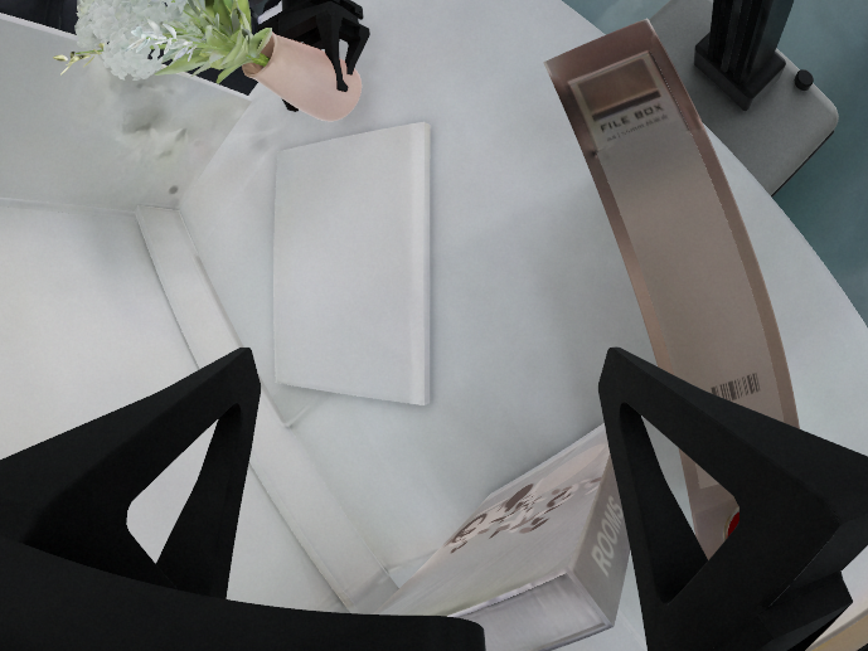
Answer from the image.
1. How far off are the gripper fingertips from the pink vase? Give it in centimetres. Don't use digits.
Thirty-eight centimetres.
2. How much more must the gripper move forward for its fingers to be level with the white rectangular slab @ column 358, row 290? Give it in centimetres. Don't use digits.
Thirty-six centimetres.
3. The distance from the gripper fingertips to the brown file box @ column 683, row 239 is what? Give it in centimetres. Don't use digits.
Thirteen centimetres.
